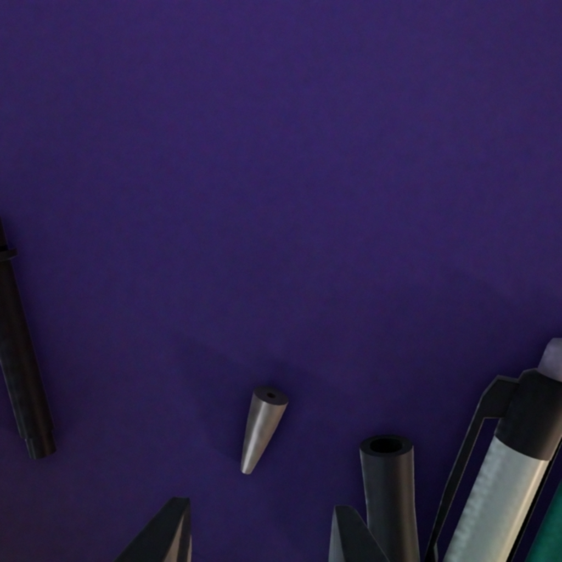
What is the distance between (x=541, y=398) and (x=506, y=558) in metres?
0.036

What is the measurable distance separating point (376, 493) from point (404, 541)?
0.039 ft

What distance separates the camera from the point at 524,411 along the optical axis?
0.130 metres

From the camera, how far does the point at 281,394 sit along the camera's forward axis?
139 mm

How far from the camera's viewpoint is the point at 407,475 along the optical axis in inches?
5.26

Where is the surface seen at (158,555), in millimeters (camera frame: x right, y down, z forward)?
(-16, 35, 83)

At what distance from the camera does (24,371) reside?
0.441 ft

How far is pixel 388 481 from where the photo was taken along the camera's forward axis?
13.3 cm

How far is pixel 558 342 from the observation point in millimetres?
130

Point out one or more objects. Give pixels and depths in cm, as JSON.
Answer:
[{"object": "silver pen tip cone", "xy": [258, 433], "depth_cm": 13.6}, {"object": "white pen", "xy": [509, 472], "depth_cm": 13.1}]

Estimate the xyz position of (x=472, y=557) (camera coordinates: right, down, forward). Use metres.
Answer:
(0.039, 0.057, 0.135)

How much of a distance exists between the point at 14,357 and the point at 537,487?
10.9 cm

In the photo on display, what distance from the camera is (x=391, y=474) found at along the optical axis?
13.2 centimetres

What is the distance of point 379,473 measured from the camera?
133 millimetres

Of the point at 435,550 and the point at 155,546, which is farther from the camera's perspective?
the point at 435,550

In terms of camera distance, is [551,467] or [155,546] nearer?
[155,546]
